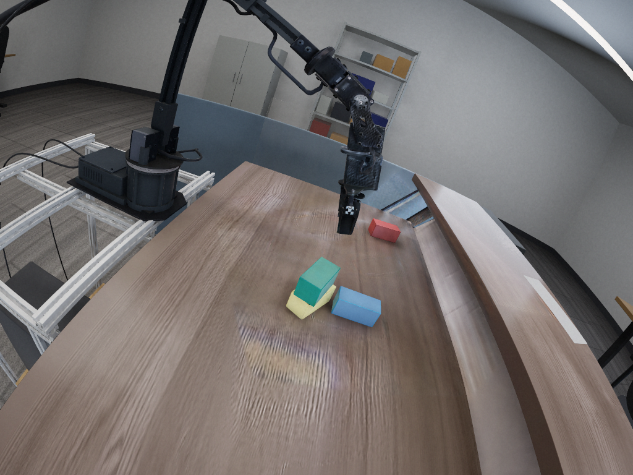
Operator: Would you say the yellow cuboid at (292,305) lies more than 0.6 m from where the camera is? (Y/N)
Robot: N
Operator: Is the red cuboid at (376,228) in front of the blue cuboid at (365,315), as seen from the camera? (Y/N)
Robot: N
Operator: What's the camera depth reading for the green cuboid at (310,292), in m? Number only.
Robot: 0.34
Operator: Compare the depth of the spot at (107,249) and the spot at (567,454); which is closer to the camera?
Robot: spot at (567,454)
